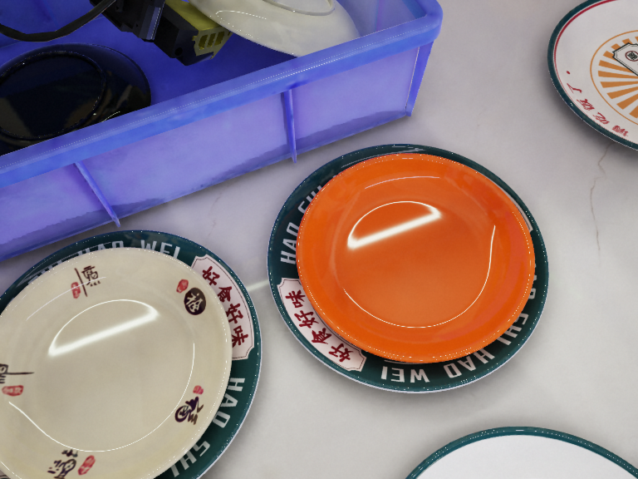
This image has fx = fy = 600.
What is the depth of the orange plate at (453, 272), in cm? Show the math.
True size ≈ 15.1 cm
Edge pixels: (309, 204), (521, 311)
Size in the image = sqrt((521 - 309)^2 + (311 - 204)^2) = 237 px
Depth = focal length * true size / size in the image = 600 * 15.1 / 237 = 38.2 cm
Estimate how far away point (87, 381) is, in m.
0.364
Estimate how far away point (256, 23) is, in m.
0.416
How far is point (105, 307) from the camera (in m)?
0.387
